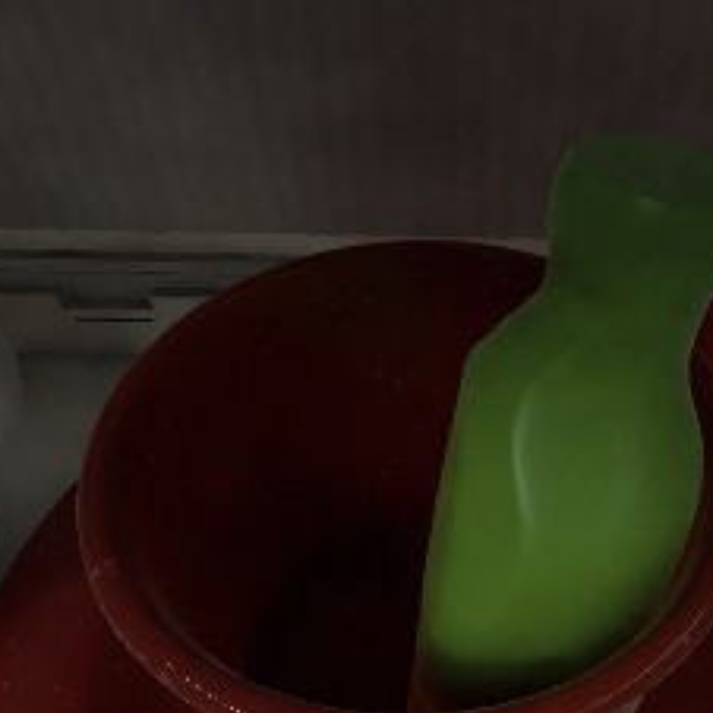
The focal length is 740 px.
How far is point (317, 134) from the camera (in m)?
0.27
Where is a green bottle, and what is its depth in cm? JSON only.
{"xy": [638, 272], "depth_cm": 6.7}
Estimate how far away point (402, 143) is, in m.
0.27
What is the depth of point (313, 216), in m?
0.29
